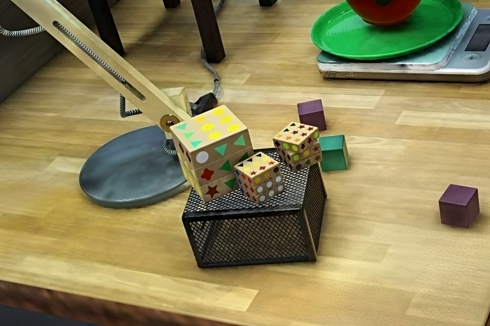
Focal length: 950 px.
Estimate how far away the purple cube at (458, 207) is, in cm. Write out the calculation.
Actual span ≈ 3.6 cm
Opposite edges: (455, 226), (462, 186)
Apparent span = √((462 − 455)² + (226 − 186)²) = 41 px
Distance = focal length × actual span / apparent span = 950 × 3.6 / 41 = 83.4 cm
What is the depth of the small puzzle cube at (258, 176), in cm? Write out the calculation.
Actual span ≈ 4.1 cm
Opposite edges: (248, 157), (271, 198)
Apparent span = √((271 − 248)² + (198 − 157)²) = 47 px
Distance = focal length × actual span / apparent span = 950 × 4.1 / 47 = 82.9 cm
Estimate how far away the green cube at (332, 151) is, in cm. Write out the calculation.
Actual span ≈ 3.6 cm
Opposite edges: (331, 135), (335, 170)
Apparent span = √((335 − 331)² + (170 − 135)²) = 35 px
Distance = focal length × actual span / apparent span = 950 × 3.6 / 35 = 97.7 cm
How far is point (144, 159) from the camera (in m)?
1.019
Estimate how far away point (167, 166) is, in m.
0.996
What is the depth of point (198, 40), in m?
1.276
